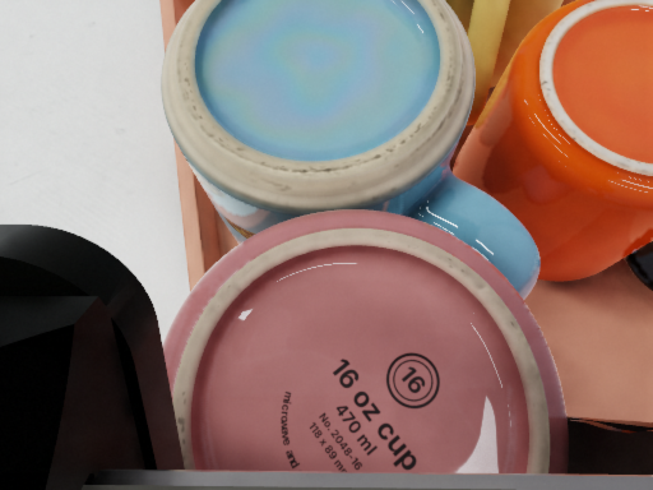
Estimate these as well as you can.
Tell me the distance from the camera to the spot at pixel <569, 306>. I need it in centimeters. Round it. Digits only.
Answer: 21
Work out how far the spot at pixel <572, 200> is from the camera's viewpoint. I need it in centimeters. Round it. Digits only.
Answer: 15
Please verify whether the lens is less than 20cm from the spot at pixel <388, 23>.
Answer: Yep.
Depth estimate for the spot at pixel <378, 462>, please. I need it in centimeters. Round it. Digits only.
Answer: 9
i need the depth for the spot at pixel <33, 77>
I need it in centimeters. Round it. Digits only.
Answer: 29
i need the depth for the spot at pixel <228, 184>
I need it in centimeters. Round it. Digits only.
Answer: 11
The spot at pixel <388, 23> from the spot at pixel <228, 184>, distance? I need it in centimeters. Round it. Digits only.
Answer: 6
